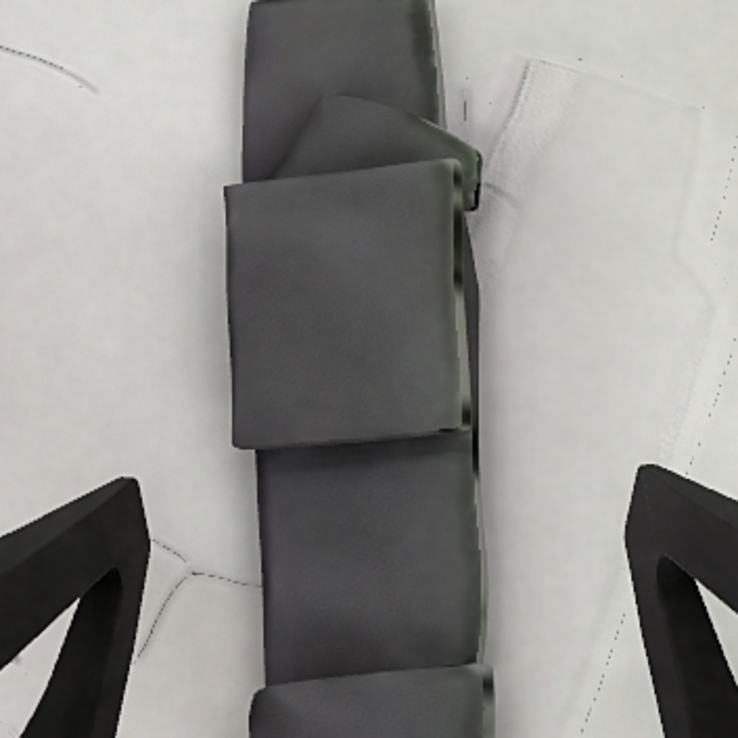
<question>Measure the straight-line distance from the point at 707,291 to the point at 400,684. [inches] Just the number.</question>
<answer>4.3</answer>
<question>distance the point at 30,638 and the point at 107,362
[inches] Just the number.</question>
<answer>3.8</answer>
<question>Which sits in front relative to the camera, the point at 709,567 or the point at 707,291?</question>
<answer>point at 709,567</answer>
<question>Estimate the camera's range to the point at 400,684. [inches] Just the number.</question>
<answer>5.5</answer>
<question>13 in — is the point at 636,24 closer than that to the camera? Reply YES or NO.</question>
<answer>YES.</answer>
<question>Checking: how far is the point at 107,362 from my camera right now (inches)? Just the number.</question>
<answer>6.6</answer>
<question>Estimate how far from the lens the point at 30,638 is. [inches] Just the number.</question>
<answer>3.0</answer>
